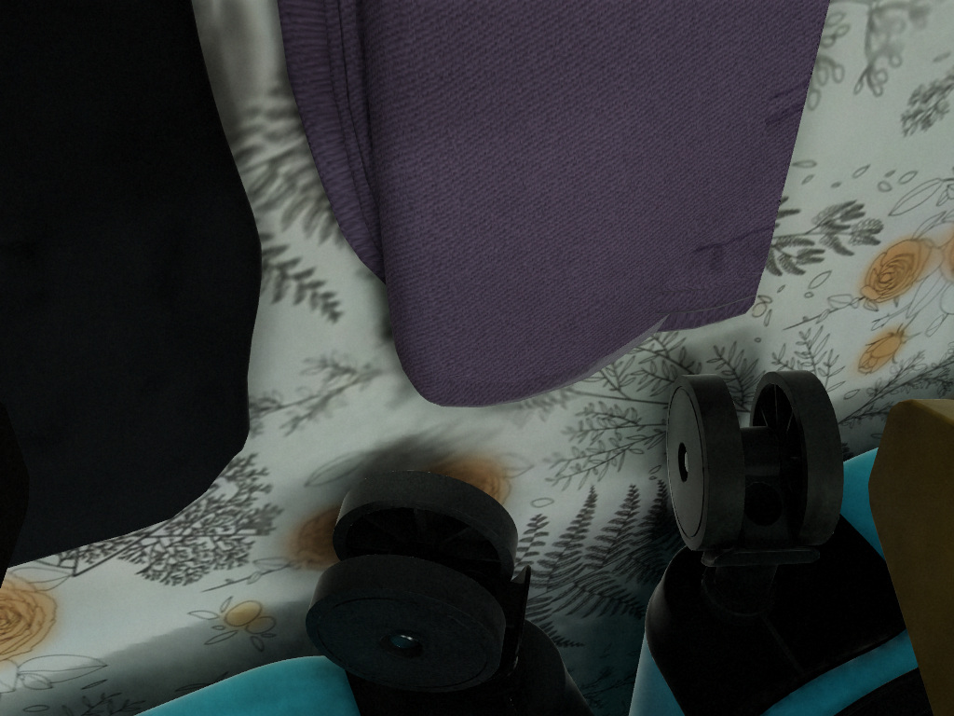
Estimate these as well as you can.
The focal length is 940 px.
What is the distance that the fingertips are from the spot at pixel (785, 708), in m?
0.232
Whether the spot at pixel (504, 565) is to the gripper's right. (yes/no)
yes
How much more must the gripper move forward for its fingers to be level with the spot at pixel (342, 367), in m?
0.141
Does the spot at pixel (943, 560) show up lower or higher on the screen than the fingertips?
lower
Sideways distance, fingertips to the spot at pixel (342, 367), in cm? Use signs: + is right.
-3.5
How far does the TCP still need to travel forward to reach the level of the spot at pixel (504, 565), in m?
0.124
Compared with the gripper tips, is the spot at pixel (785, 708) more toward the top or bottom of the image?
bottom
